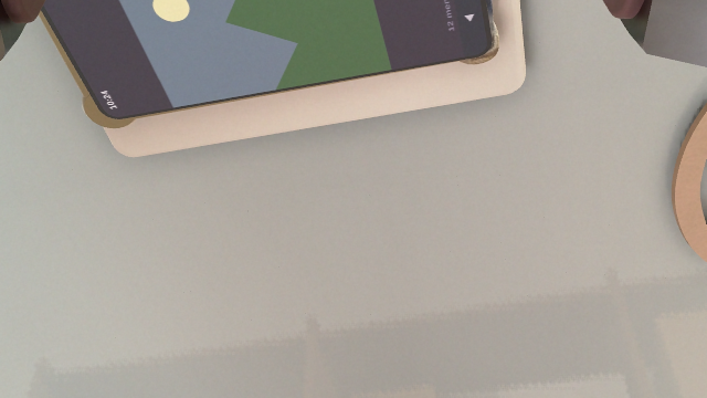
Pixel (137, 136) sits 35.6 cm from the camera.
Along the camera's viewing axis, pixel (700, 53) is 11.7 cm out.
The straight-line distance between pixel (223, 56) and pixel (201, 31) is 1.3 cm.
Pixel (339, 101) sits 34.5 cm from the camera.
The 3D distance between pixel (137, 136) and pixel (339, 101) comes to 8.7 cm.
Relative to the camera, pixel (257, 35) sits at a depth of 30.7 cm.
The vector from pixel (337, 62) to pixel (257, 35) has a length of 3.1 cm.
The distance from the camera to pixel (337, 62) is 31.6 cm.
